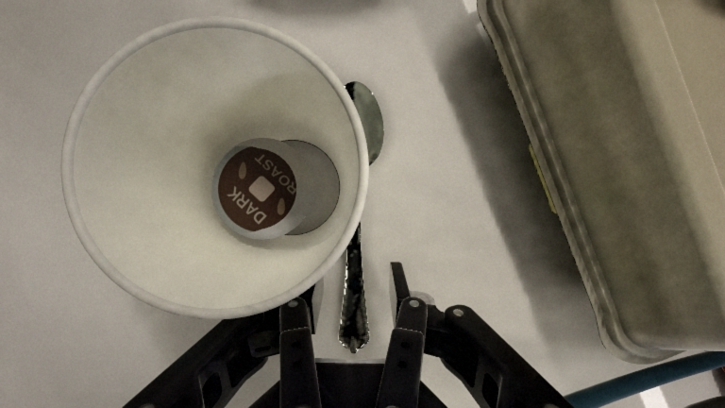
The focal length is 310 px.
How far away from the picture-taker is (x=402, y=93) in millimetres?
205

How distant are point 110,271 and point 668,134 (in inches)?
8.30

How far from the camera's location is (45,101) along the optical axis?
0.671 feet

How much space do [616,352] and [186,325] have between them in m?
0.262

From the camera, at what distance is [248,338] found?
13.2 centimetres

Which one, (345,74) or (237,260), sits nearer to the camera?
(237,260)

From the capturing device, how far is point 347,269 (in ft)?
0.657

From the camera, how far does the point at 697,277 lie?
0.136 meters

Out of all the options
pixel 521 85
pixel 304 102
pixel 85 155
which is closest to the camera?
pixel 85 155

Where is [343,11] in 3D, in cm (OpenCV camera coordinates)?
(-1.3, -12.7, 20.5)

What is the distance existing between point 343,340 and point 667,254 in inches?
6.98

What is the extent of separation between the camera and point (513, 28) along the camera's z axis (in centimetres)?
16.5

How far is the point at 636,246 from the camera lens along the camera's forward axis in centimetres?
15.1

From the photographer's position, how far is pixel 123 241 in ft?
0.327

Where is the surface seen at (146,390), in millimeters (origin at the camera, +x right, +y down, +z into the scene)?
(-69, 59, 99)

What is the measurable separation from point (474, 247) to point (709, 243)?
0.105 m

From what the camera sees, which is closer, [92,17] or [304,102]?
[304,102]
